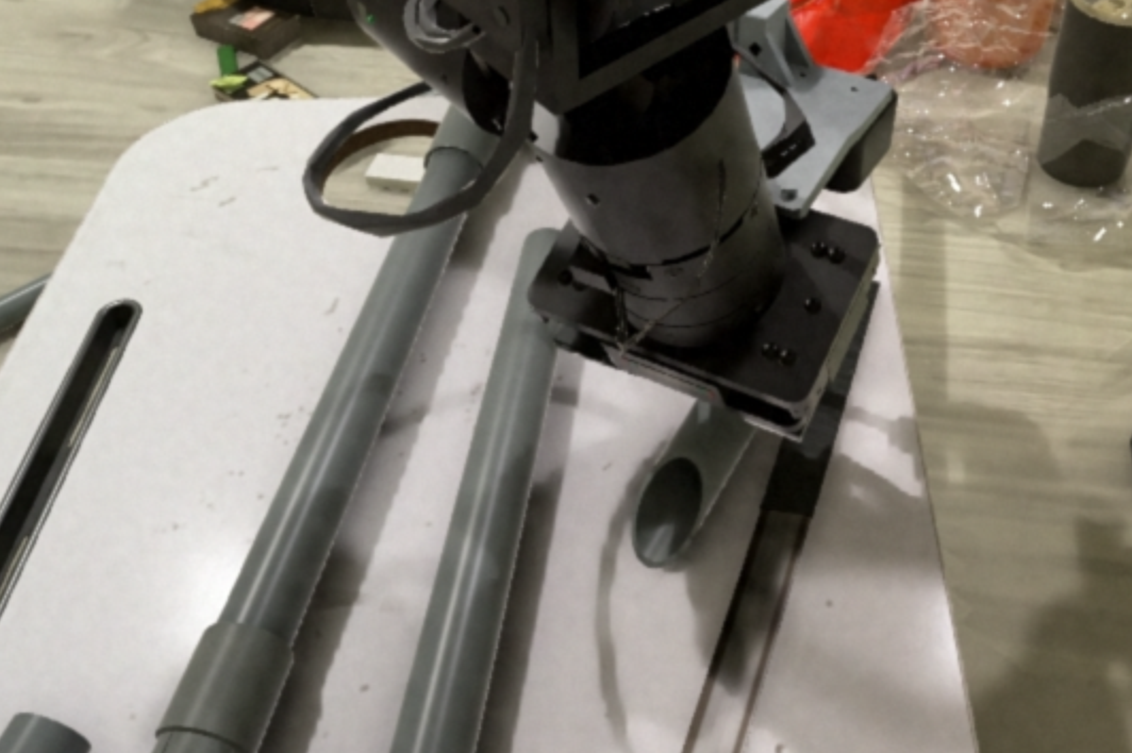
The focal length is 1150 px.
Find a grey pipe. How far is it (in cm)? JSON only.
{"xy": [681, 488], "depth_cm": 44.4}
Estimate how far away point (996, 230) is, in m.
0.909
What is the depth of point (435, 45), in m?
0.258
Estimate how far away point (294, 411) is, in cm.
48.2
